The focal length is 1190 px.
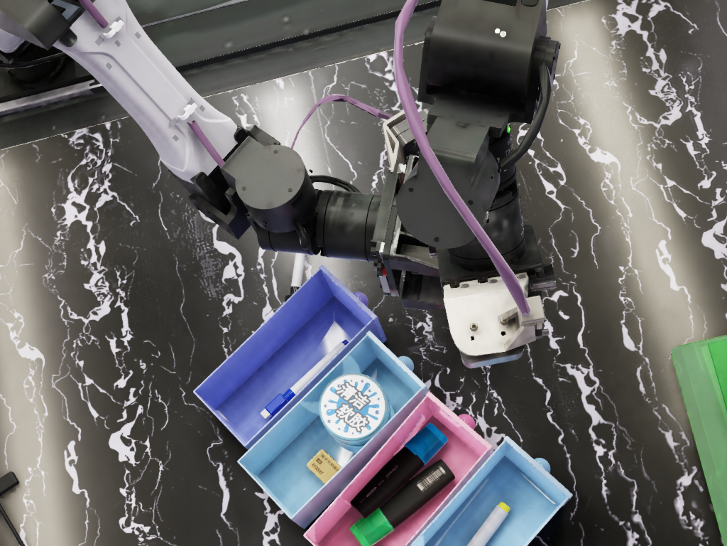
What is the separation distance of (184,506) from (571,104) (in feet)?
1.829

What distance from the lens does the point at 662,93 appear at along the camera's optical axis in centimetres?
121.5

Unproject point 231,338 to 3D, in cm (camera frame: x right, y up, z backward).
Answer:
(-13.1, -6.5, -118.9)

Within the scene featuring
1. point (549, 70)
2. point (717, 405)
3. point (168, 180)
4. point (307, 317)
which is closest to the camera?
point (549, 70)

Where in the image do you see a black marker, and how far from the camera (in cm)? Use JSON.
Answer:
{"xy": [422, 495], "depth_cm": 109.7}

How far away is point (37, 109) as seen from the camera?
1313 millimetres

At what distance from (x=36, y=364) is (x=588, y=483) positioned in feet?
1.827

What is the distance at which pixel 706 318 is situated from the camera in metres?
1.137

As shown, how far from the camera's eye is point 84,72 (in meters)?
1.294

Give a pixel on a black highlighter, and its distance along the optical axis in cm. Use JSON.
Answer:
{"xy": [383, 486], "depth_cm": 109.8}

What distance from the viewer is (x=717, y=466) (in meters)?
1.087

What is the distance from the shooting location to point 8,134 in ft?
4.289

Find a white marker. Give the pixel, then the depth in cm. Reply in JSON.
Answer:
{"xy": [478, 540], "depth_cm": 108.1}

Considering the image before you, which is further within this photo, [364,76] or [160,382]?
[364,76]

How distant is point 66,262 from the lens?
1238 millimetres

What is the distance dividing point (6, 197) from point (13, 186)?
14 millimetres

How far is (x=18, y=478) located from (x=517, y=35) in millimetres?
689

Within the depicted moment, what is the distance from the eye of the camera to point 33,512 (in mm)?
1158

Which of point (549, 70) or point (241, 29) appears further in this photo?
point (241, 29)

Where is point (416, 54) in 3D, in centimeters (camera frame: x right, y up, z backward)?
(5.6, 23.1, -126.4)
